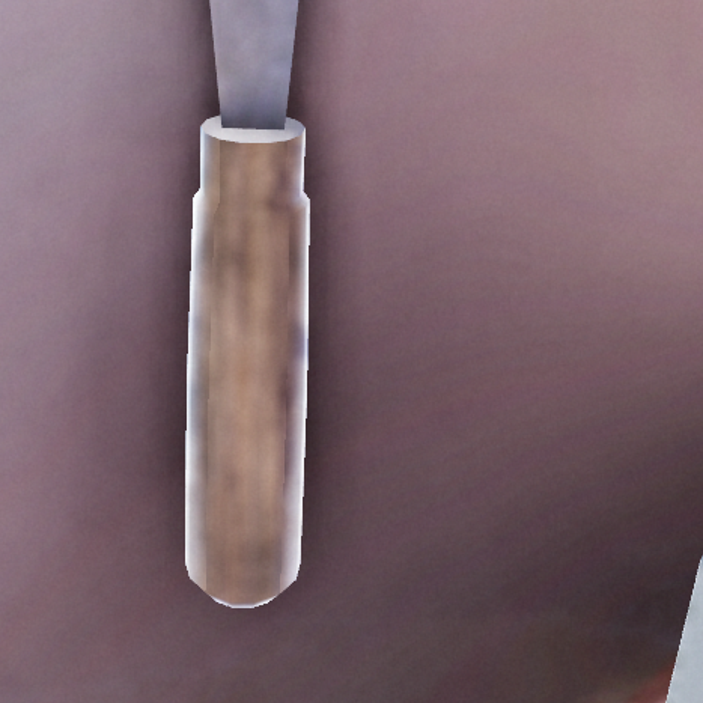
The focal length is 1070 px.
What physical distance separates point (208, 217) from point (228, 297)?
18mm

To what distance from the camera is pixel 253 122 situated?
0.716ft

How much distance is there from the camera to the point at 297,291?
231 millimetres

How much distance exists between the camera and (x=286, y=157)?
21.5 cm

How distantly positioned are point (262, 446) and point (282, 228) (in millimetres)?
52

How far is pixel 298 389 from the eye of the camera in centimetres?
24.4

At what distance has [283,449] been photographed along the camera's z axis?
0.246 m

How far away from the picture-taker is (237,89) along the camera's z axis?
21.5cm

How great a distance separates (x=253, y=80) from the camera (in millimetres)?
214

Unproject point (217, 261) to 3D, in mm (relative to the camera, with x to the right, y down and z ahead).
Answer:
(-29, -19, 223)

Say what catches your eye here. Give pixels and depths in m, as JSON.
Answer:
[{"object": "wooden-handled blade", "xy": [253, 438], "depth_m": 0.241}]

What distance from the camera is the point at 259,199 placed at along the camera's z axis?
21.7 cm

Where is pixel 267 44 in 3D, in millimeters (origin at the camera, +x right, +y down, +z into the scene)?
(-17, -62, 210)
